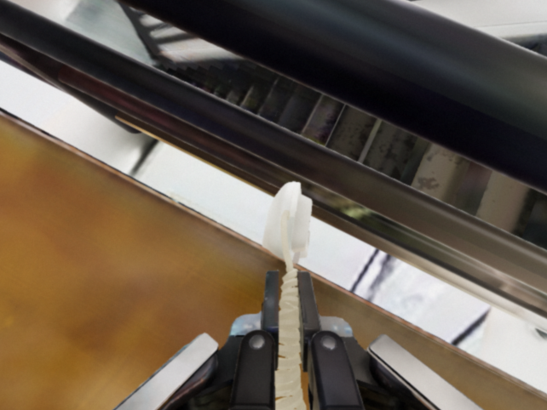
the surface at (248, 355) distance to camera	77 millimeters
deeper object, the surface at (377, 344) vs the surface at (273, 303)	The surface at (273, 303)
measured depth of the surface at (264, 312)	97 millimeters
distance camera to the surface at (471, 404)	62 millimeters
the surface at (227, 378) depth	76 millimeters
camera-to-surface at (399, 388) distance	68 millimeters
